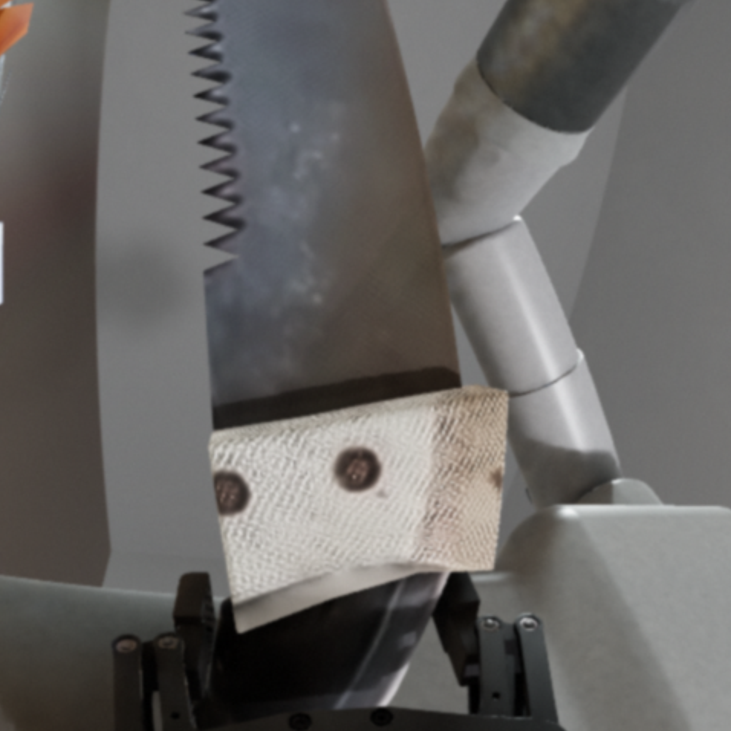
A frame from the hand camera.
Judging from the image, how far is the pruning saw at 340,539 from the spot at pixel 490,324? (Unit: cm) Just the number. 34.0
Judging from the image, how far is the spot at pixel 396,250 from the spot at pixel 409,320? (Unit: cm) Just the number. 1.8
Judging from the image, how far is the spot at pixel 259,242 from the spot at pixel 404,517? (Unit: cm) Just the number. 7.5
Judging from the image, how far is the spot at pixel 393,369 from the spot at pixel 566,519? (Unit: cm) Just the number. 23.2
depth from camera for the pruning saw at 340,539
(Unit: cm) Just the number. 13.1
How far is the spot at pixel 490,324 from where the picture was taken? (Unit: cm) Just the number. 44.7
